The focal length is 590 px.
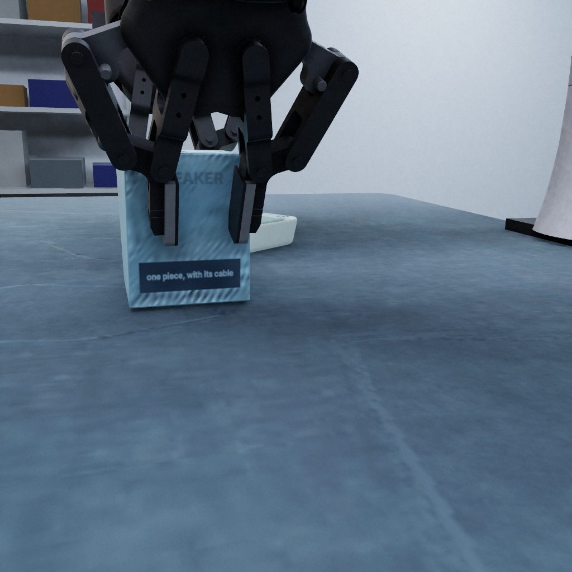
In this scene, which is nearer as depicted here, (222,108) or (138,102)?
(222,108)

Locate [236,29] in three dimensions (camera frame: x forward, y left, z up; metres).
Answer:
(0.254, 0.021, 0.110)

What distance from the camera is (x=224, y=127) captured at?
427mm

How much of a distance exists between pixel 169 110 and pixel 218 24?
4.2cm

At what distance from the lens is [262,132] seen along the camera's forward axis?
27.9 cm

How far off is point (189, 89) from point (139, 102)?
14.4cm

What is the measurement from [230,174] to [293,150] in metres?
0.047

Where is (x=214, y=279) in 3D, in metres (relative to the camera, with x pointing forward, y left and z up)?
(0.340, 0.041, 0.004)

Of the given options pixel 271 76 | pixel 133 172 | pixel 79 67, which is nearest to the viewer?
pixel 79 67

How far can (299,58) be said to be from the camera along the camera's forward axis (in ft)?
0.885

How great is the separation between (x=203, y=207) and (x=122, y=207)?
0.163 feet

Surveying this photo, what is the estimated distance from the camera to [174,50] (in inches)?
9.92

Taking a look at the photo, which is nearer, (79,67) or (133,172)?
(79,67)

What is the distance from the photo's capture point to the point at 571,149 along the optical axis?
553mm

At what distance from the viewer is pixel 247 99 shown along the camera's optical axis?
267 mm

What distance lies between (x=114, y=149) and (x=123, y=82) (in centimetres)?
15.0

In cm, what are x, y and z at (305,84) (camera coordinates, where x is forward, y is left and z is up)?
(28.4, -1.0, 9.7)

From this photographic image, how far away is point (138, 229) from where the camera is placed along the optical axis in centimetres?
31.9

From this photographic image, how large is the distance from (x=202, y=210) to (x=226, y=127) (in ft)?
0.344

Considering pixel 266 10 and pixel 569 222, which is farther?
pixel 569 222

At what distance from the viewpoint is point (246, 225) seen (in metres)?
0.314

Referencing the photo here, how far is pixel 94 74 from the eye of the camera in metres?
0.248

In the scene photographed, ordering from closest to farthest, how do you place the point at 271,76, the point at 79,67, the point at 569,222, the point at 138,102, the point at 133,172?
the point at 79,67 < the point at 271,76 < the point at 133,172 < the point at 138,102 < the point at 569,222
